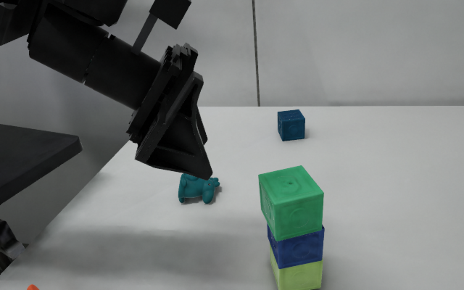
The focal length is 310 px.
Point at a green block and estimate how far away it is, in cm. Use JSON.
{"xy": [289, 195], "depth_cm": 31.3}
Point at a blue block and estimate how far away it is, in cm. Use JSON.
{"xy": [291, 127], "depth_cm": 70.7}
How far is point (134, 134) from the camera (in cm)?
30.2
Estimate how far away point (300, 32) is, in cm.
79.2
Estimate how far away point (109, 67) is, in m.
0.28
